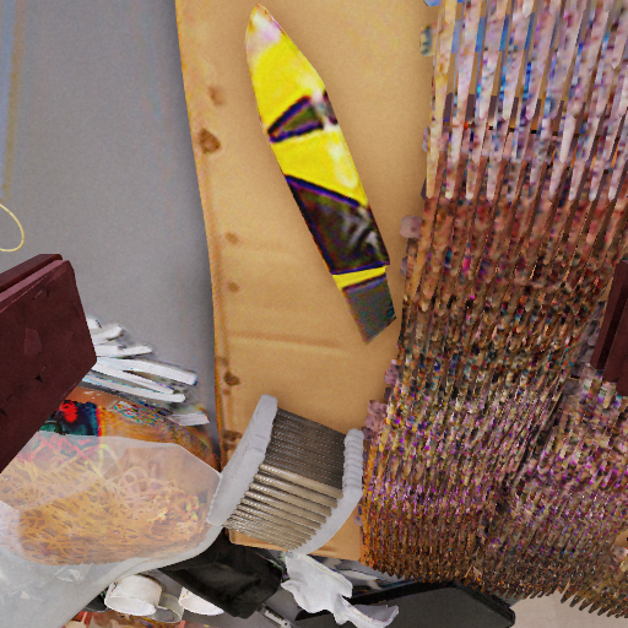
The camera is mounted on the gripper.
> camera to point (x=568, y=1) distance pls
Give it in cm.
9.5
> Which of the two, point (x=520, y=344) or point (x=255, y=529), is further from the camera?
point (x=255, y=529)
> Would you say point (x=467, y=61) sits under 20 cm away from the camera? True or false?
true
